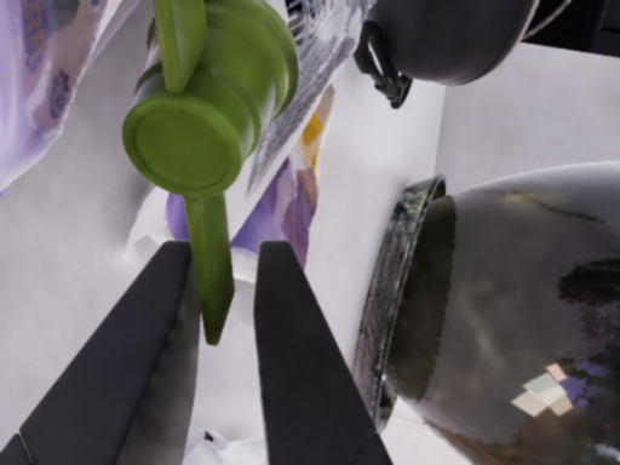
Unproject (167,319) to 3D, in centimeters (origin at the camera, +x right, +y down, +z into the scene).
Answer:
(-1.6, 1.0, 8.6)

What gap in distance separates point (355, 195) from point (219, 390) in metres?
0.147

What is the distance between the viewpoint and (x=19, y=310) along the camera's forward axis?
0.118 m

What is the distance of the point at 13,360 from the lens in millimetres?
120

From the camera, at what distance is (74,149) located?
0.122m

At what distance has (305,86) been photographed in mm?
121

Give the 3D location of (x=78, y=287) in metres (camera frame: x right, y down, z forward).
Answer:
(-0.041, 0.010, 0.133)

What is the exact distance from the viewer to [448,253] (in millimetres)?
447

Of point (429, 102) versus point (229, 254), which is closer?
point (229, 254)

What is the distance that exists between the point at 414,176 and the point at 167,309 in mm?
451

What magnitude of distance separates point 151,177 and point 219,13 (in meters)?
0.019

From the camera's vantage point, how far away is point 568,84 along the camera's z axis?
1.971 feet

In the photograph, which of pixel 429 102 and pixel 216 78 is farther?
pixel 429 102

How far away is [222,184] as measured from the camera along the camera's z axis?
7.7cm

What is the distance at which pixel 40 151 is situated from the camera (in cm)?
8.1

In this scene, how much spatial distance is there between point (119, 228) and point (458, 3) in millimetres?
137

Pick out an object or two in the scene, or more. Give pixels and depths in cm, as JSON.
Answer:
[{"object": "food pouch", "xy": [240, 58], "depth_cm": 7.8}]
